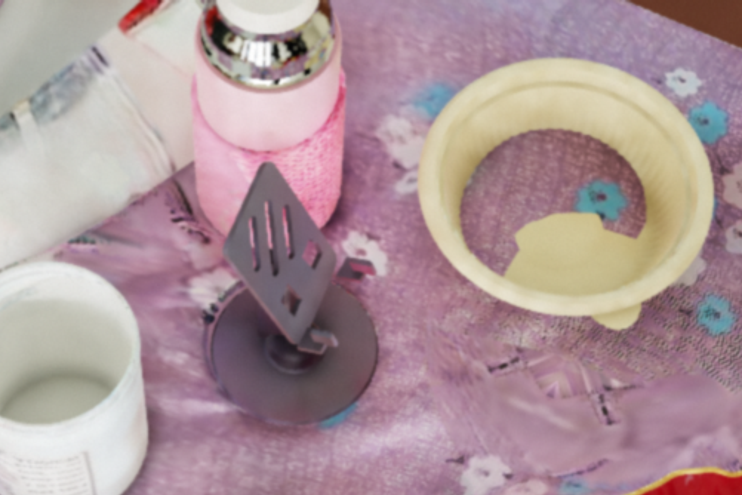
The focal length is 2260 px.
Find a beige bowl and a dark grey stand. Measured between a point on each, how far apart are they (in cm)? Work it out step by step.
Beige bowl: at (597, 285), depth: about 118.8 cm
Dark grey stand: at (305, 357), depth: about 114.5 cm
Offset in the image plane: about 15.6 cm
Depth offset = 118.8 - 114.5 = 4.3 cm
Straight-line distance = sqrt(offset in the image plane^2 + depth offset^2) = sqrt(15.6^2 + 4.3^2) = 16.2 cm
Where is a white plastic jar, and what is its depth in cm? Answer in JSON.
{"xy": [39, 331], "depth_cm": 110.5}
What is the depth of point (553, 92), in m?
1.20
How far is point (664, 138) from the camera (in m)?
1.19
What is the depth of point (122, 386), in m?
1.03
